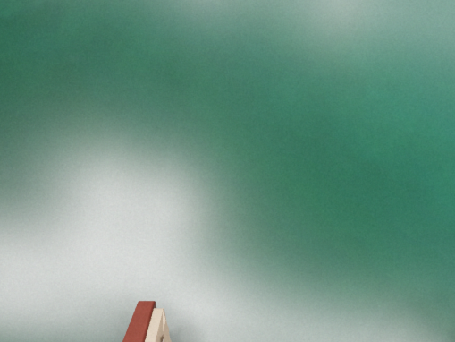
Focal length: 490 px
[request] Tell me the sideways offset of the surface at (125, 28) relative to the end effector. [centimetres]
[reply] 5.2 centimetres left
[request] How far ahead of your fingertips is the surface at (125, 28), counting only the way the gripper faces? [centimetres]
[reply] 6.8 centimetres
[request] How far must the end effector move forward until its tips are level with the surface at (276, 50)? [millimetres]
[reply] 63 millimetres
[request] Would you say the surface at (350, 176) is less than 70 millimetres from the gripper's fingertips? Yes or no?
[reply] yes
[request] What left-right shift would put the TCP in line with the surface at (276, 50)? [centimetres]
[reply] 1.0 centimetres left
